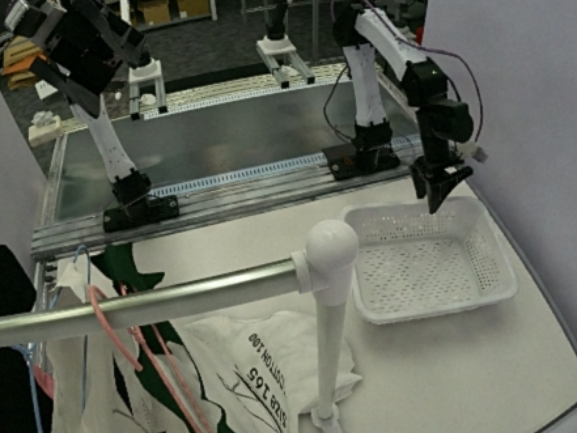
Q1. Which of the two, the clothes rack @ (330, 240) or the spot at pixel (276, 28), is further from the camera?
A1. The spot at pixel (276, 28)

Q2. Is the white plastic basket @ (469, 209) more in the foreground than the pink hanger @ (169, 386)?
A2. Nope

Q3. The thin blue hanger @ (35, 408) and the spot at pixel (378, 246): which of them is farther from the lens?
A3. The spot at pixel (378, 246)

